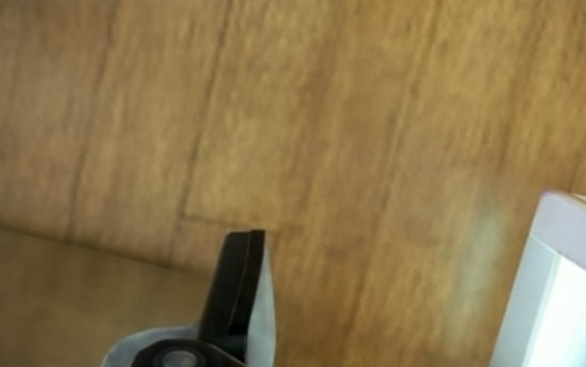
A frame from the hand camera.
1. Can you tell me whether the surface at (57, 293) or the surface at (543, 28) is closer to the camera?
the surface at (57, 293)
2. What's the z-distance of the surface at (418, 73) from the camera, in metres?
roughly 1.31 m
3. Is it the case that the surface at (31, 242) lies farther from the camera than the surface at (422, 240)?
no
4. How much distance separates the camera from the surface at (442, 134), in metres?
roughly 1.34 m
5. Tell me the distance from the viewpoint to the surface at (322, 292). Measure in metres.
roughly 1.36 m
